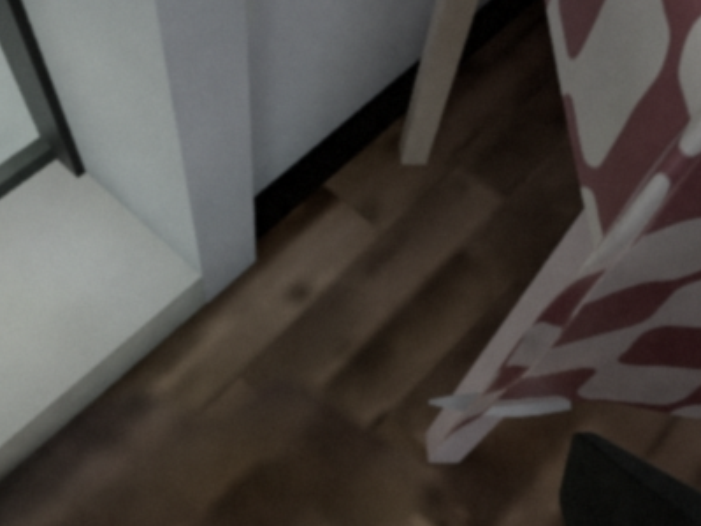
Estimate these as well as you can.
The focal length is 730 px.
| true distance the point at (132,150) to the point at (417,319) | 19.4 in |
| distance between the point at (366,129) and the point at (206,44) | 21.7 in |
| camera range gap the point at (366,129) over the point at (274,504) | 10.3 in |
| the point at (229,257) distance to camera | 41.7 in |
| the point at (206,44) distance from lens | 27.7 in |
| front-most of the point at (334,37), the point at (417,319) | The point at (334,37) |
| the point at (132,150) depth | 34.9 in |
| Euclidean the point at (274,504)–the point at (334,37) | 24.6 in |
